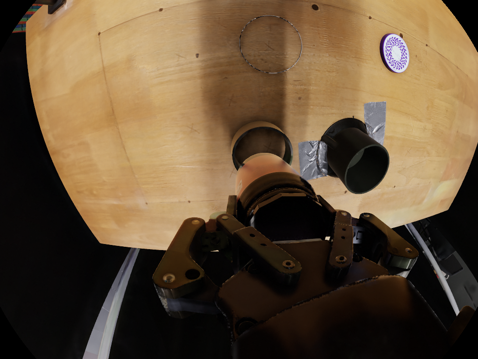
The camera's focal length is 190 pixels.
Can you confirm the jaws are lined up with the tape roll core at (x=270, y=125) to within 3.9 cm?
No.
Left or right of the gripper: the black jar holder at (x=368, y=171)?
Right.
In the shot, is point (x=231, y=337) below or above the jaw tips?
Below.
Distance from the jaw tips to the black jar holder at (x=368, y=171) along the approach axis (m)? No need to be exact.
Approx. 0.08 m.
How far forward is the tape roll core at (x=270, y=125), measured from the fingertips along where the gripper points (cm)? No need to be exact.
Approx. 8 cm.
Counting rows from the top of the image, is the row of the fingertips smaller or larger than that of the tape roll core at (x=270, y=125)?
Larger.
